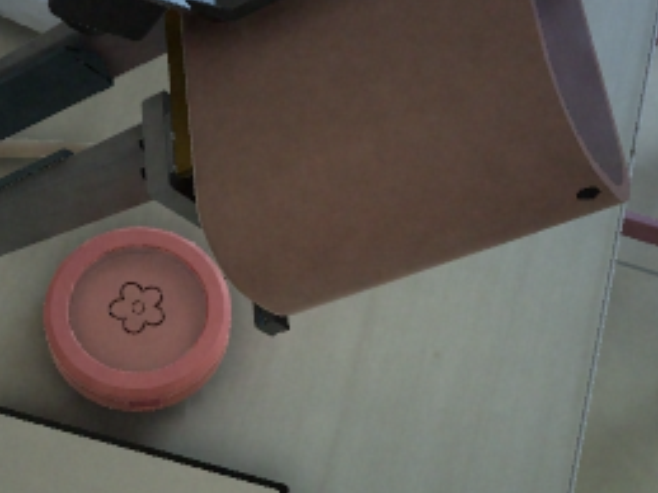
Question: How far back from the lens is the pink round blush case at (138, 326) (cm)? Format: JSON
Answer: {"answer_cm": 38.7}

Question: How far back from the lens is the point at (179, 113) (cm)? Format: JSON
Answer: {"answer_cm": 28.6}

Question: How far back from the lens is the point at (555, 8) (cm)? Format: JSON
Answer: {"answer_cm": 25.8}

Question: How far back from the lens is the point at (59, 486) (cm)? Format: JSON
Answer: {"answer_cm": 36.6}

